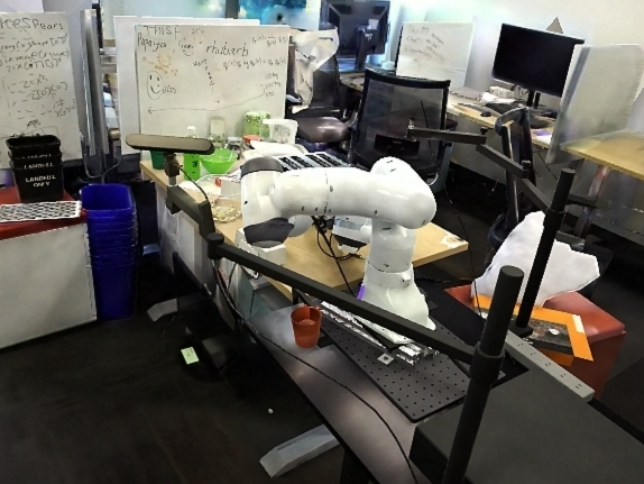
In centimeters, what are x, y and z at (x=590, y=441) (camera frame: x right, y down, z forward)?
(52.5, 39.0, 110.3)

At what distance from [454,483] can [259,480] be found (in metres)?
1.15

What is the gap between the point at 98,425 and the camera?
2.08m

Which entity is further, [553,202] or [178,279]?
[178,279]

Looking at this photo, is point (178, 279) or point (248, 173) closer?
point (248, 173)

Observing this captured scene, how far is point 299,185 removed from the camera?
4.071 ft

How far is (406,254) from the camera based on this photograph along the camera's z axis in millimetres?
1374

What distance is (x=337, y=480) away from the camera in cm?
195.8

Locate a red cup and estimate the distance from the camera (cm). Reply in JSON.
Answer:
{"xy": [310, 314], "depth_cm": 143.9}

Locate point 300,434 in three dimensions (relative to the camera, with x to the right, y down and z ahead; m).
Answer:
(-0.082, 0.718, 2.127)

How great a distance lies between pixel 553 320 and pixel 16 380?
2.01 metres

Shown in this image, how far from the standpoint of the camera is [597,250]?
280.5cm

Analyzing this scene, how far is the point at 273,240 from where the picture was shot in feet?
4.28

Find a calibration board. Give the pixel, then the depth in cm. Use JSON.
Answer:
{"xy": [57, 210], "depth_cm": 229.8}

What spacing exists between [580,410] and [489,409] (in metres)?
0.20

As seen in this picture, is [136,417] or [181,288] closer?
[136,417]

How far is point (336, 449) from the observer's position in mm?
2076

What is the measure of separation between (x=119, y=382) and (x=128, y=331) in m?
0.33

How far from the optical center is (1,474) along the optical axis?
1858mm

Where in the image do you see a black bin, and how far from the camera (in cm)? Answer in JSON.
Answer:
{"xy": [45, 186], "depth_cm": 235.2}
